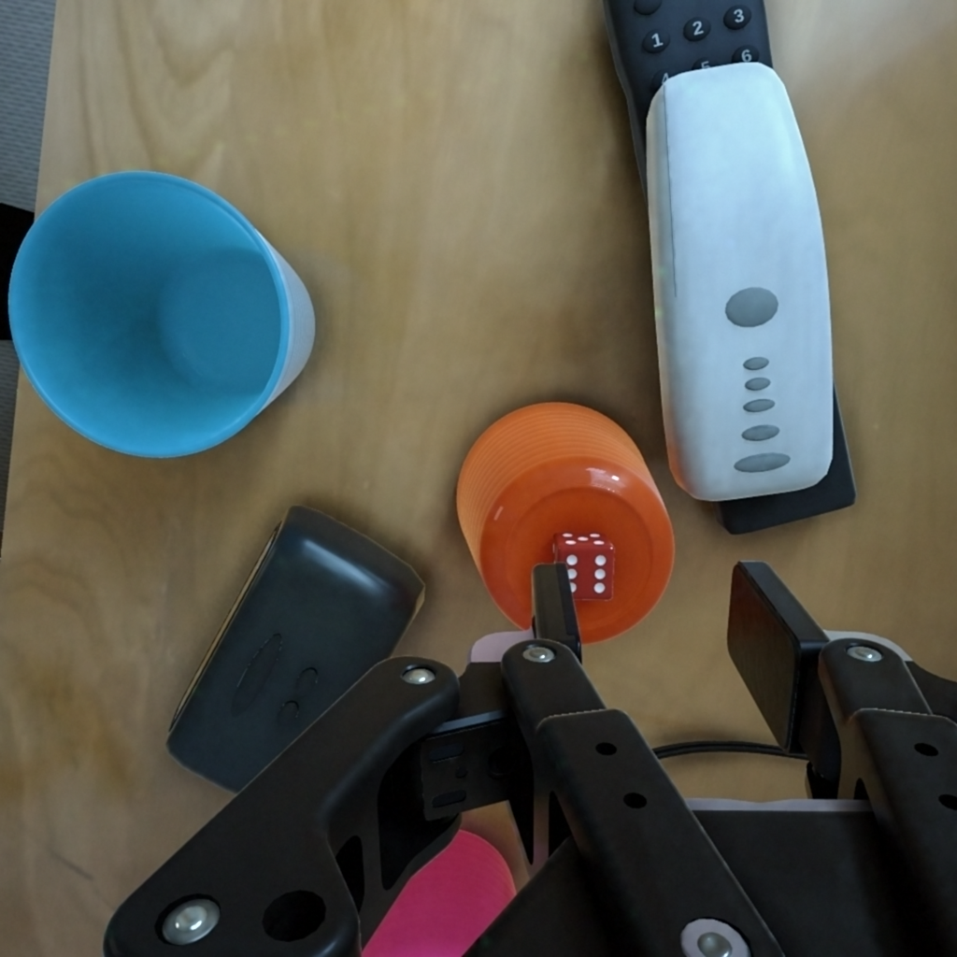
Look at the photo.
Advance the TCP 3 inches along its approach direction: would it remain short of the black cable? yes
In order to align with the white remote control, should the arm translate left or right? right
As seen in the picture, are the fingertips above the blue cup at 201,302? no
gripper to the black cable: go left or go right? right
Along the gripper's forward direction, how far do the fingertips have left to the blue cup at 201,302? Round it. about 6 inches
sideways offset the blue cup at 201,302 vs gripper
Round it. left: 6 inches
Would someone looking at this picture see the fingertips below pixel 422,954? no
